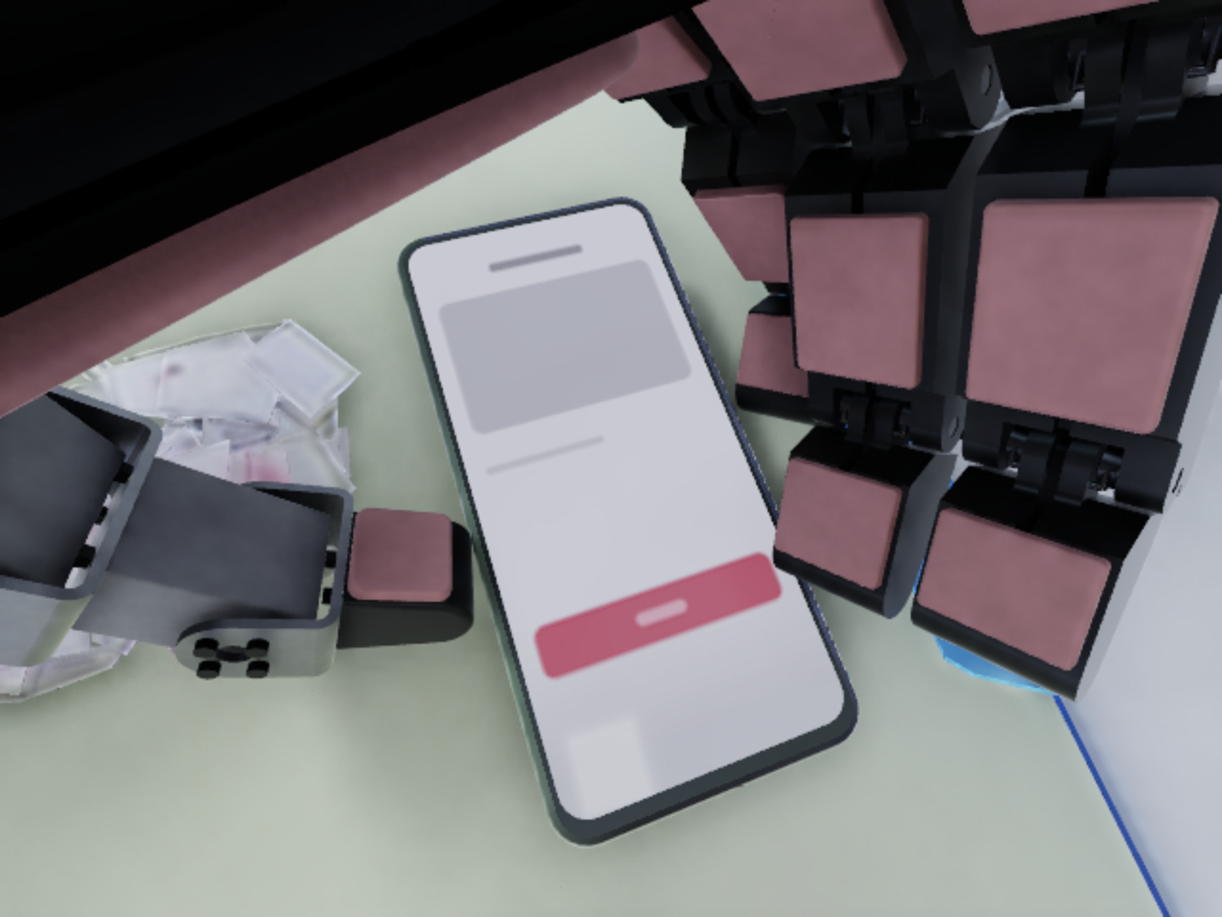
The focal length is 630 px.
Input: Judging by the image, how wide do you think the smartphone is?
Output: About 7.6cm
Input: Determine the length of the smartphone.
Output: About 16.0cm
